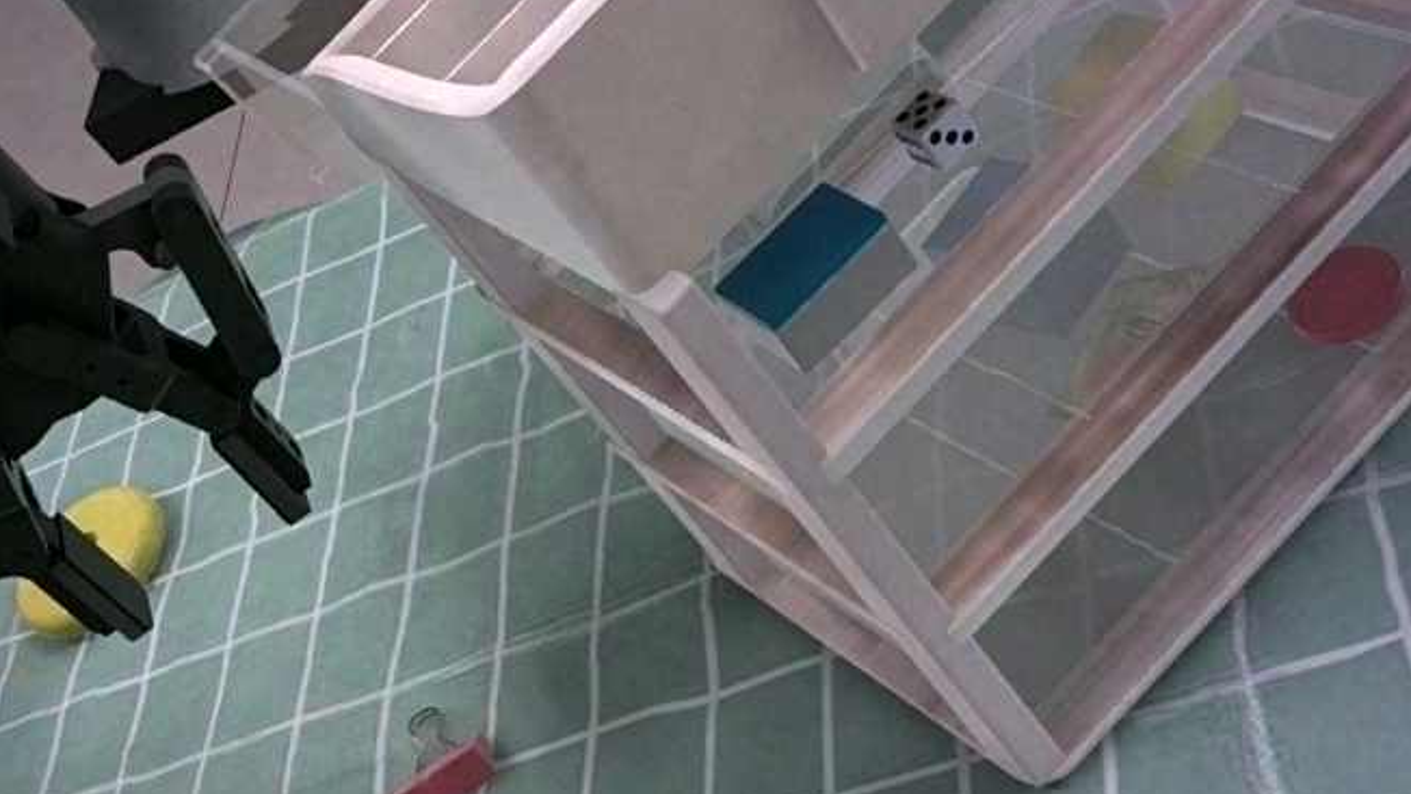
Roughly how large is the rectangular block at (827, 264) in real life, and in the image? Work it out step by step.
Real size ≈ 5.1 cm
Edges: (753, 339), (880, 212)
Size in the image = √((880 − 753)² + (339 − 212)²) = 180 px
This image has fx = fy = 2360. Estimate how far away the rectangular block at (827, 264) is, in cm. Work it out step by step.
Distance from the camera = focal length × real size ÷ size in the image = 2360 × 5.1 ÷ 180 = 66.9 cm
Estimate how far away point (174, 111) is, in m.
1.12
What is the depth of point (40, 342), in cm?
58.4
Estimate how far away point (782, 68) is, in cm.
48.1
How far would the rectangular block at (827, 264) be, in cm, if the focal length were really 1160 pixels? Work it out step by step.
Distance from the camera = focal length × real size ÷ size in the image = 1160 × 5.1 ÷ 180 = 32.9 cm
